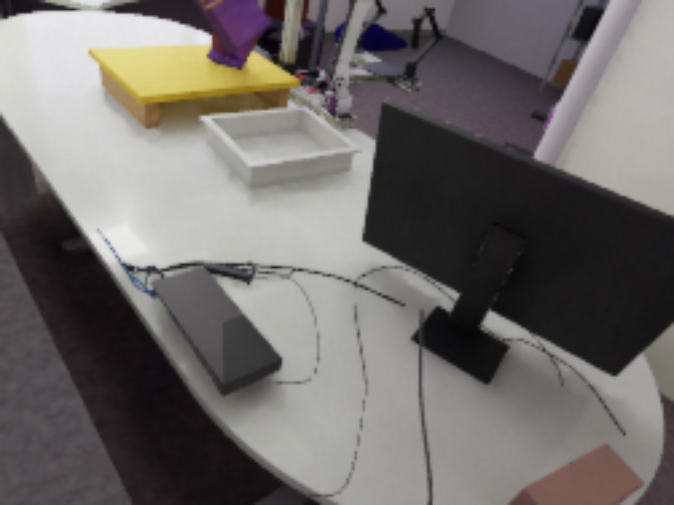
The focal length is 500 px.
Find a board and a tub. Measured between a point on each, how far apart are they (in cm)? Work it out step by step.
Board: pixel (140, 81), depth ~ 137.6 cm
Tub: pixel (267, 135), depth ~ 148.4 cm
Offset across the image ~ 35.5 cm
Depth offset = 148.4 - 137.6 = 10.8 cm
Distance = sqrt(offset across the image**2 + depth offset**2) = sqrt(35.5**2 + 10.8**2) = 37.1 cm
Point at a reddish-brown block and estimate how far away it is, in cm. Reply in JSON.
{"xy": [565, 490], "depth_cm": 58.7}
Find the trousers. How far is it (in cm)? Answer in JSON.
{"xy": [224, 1], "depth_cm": 143.2}
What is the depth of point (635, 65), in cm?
175.2
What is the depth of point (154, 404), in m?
1.583
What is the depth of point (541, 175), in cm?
73.9
